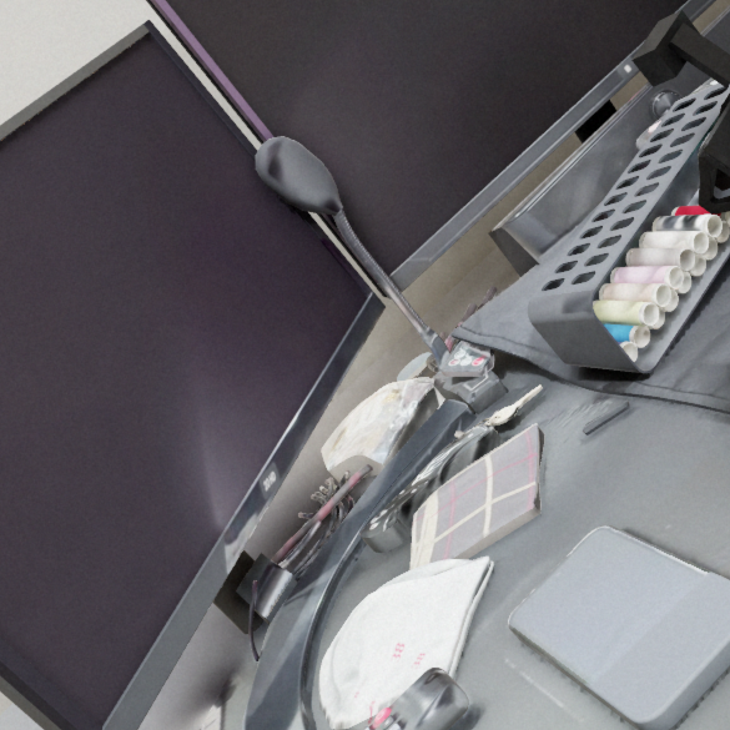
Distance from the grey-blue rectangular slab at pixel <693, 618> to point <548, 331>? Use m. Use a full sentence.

The direct distance between point <548, 331> and the grey-blue rectangular slab at pixel <693, 618> works out to 0.324 m.

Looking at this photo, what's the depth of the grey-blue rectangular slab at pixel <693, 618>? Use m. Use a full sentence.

The estimated depth of the grey-blue rectangular slab at pixel <693, 618> from the camera is 0.552 m.

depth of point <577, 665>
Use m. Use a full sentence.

Judging by eye, point <577, 665> is 0.585 m from the camera.

